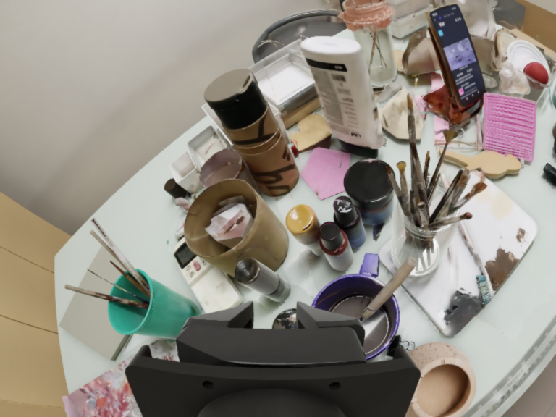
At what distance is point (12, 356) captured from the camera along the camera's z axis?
655 millimetres

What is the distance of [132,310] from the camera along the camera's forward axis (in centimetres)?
33.5

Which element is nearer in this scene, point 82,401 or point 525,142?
point 525,142

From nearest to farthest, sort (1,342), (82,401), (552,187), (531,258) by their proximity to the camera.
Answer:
(531,258)
(552,187)
(82,401)
(1,342)

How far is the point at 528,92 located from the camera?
0.32 metres

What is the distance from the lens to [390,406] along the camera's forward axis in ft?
0.25

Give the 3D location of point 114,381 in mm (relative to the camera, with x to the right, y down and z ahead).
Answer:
(-293, 310, 366)

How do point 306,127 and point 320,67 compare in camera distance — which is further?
point 306,127

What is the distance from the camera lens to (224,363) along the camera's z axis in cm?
8.8

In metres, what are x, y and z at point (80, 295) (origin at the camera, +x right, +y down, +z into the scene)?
(-0.447, 0.198, 0.492)

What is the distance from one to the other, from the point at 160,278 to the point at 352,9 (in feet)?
1.90

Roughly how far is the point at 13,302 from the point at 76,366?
925 mm

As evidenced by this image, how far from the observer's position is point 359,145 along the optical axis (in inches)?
15.73

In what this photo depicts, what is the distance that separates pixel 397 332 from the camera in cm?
29.0

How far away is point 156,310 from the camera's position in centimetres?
28.9

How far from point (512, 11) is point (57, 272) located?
196.4cm

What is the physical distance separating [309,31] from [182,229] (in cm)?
92.7
